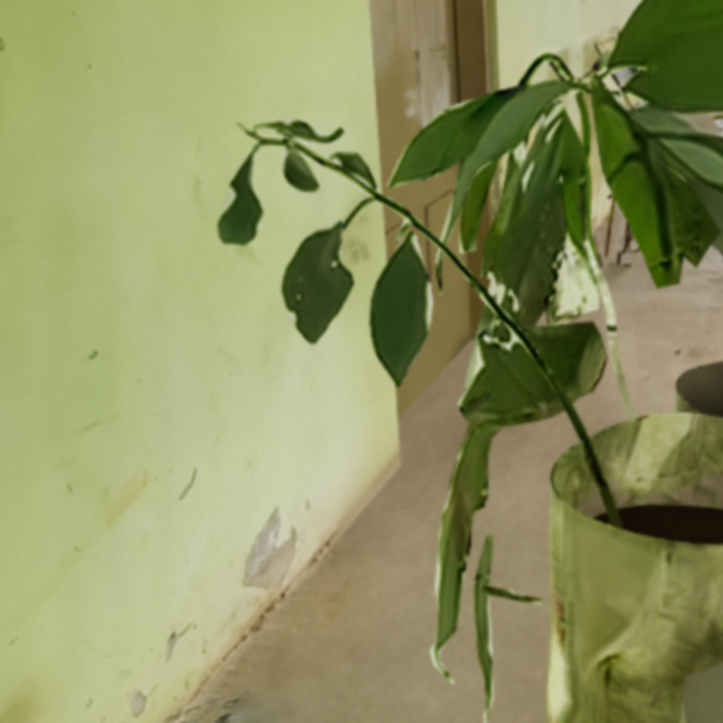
<question>Check which of the planter at column 663, row 556 and the point at column 680, row 45 is farther from the camera.
A: the planter at column 663, row 556 B: the point at column 680, row 45</question>
<answer>B</answer>
<question>Estimate the depth separation of the point at column 694, row 171 relative to the point at column 637, row 599.
A: 6 centimetres B: 11 centimetres</question>
<answer>B</answer>
<question>Compute the depth of the potted plant at column 689, row 182 in camera coordinates.
A: 31 centimetres B: 49 centimetres C: 20 centimetres D: 12 centimetres</question>
<answer>B</answer>
<question>Find the depth of the point at column 653, row 499.
A: 42 centimetres B: 91 centimetres</question>
<answer>A</answer>
<question>How far is the planter at column 663, row 556 from the point at column 691, row 397?
A: 10 centimetres B: 41 centimetres C: 20 centimetres D: 84 centimetres</question>
<answer>C</answer>
<question>Checking: how far is the point at column 691, row 397 from my camera right now?
A: 80 centimetres B: 52 centimetres C: 125 centimetres</question>
<answer>B</answer>
<question>Length of the straight line joining the point at column 694, row 171 and the potted plant at column 689, row 182?
A: 2 centimetres B: 4 centimetres</question>
<answer>B</answer>
